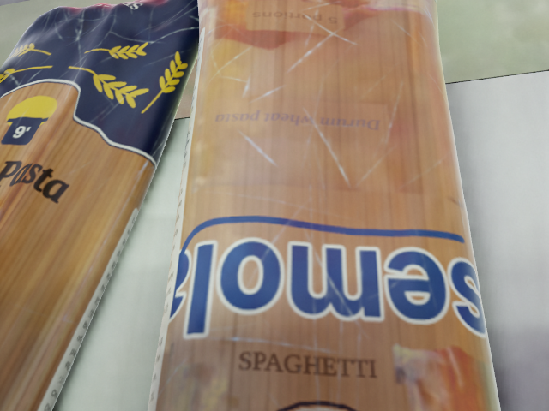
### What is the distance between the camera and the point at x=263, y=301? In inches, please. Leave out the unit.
5

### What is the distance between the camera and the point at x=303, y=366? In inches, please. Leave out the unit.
5

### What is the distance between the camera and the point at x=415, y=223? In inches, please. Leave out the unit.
6

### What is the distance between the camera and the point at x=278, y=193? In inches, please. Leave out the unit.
6

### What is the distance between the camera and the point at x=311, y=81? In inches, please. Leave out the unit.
6

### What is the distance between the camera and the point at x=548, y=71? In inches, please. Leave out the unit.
8

